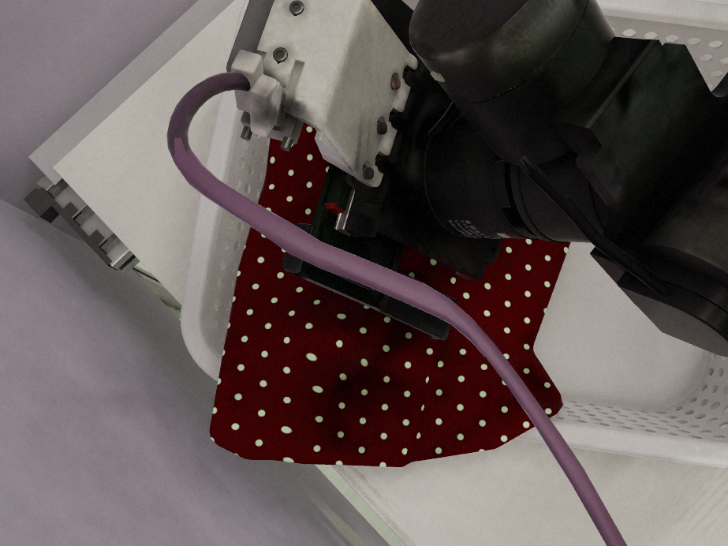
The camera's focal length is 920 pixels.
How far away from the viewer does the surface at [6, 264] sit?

Roughly 56 cm.

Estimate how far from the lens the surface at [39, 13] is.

Roughly 58 cm.

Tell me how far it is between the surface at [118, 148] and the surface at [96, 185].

Roughly 3 cm.

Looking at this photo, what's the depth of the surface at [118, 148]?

Roughly 68 cm.

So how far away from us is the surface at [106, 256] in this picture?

Roughly 67 cm.

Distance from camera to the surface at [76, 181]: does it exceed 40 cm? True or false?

True.

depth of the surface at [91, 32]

Roughly 64 cm.

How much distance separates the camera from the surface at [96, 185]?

Roughly 68 cm.

